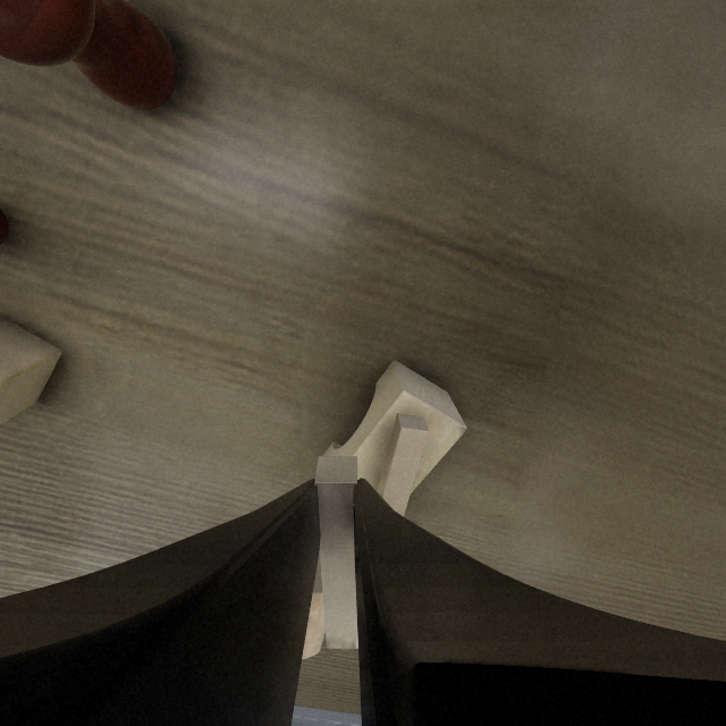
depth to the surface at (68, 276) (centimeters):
14
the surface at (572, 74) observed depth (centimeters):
12
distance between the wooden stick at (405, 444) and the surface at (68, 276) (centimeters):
14
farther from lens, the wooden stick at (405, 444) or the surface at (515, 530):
surface at (515, 530)
